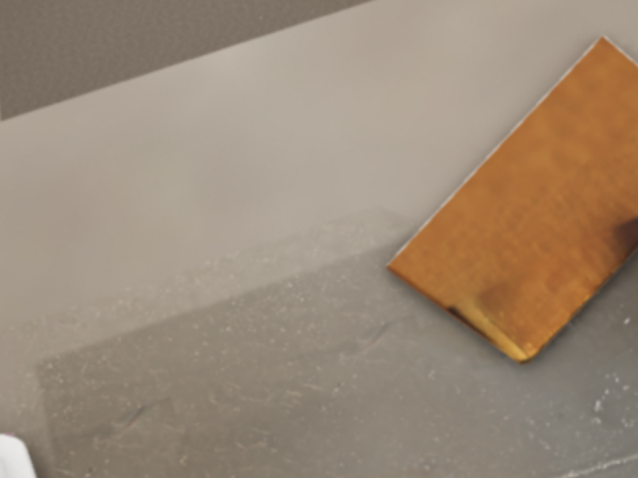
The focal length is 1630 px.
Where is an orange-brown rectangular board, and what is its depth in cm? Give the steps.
Location: (599, 118)
Edges: (497, 148), (621, 266)
Size in pixels = sqrt((621 - 497)^2 + (266 - 148)^2) = 171 px
True size: about 18.2 cm
Depth = focal length * true size / size in pixels = 1630 * 18.2 / 171 = 173.5 cm
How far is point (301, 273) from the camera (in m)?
1.641
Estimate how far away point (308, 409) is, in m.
1.565
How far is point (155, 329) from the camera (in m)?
1.626
